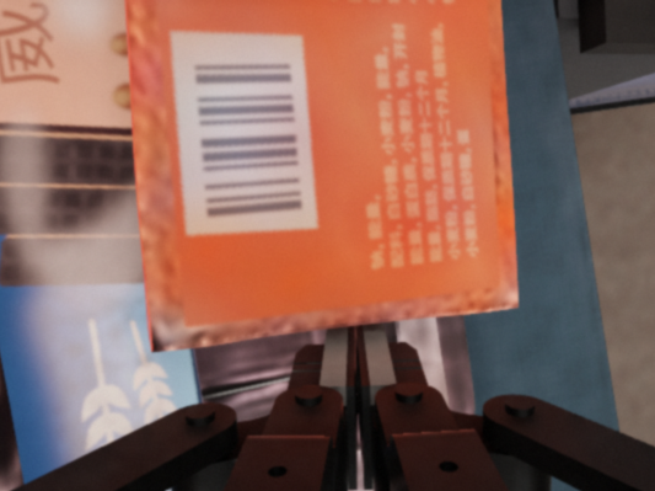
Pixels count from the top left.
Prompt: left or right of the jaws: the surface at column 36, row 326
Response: left

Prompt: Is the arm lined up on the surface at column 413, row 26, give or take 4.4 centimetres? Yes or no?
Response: no

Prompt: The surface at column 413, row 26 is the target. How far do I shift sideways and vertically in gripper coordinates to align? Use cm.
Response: 1.3 centimetres to the right, 7.9 centimetres up

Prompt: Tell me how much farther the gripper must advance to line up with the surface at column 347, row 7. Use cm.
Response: 0.8 centimetres

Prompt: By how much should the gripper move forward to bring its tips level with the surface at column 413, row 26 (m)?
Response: 0.012 metres

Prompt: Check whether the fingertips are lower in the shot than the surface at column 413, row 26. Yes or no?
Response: yes

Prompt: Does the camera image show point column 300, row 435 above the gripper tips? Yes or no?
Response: no

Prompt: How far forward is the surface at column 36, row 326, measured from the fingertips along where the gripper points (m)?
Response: 0.026 metres

